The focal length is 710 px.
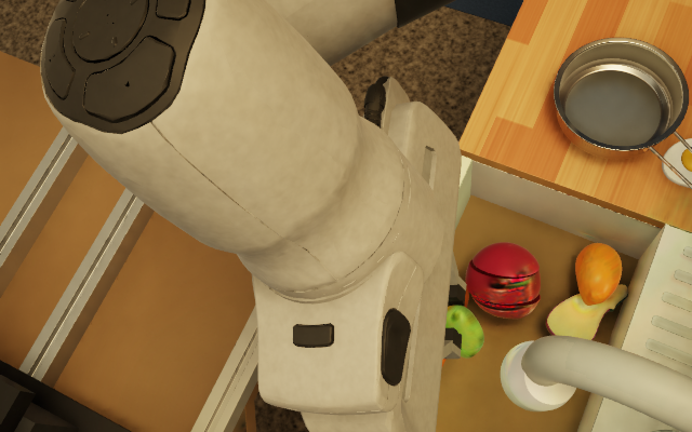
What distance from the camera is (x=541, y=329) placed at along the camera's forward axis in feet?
1.915

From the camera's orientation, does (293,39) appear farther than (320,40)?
No

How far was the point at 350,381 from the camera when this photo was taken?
0.980 ft

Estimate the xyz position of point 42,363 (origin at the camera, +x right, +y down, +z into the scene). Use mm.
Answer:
(-222, 108, 519)

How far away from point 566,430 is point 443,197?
25.7cm

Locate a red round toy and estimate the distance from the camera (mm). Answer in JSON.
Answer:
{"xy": [482, 281], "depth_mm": 550}

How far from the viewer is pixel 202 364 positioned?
523 mm

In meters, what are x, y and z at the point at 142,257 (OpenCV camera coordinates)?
(-0.161, 0.033, 0.559)

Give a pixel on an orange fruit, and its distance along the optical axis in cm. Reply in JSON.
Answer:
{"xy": [595, 270], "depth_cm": 55.0}

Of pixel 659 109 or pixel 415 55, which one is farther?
pixel 415 55

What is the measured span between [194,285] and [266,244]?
29.4cm

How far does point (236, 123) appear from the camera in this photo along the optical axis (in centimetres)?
22.5

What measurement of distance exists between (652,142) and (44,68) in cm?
41.6

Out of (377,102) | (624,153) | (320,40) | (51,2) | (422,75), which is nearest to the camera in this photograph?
(320,40)

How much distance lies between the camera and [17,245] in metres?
0.560

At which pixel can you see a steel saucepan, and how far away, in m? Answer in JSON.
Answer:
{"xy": [594, 105], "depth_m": 0.551}

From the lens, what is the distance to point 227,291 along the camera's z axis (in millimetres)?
540

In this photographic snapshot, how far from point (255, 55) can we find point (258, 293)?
138 mm

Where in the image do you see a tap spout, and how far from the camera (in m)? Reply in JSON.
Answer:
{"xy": [623, 375], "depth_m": 0.261}

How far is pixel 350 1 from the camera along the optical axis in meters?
0.292

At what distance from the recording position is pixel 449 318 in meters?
0.443
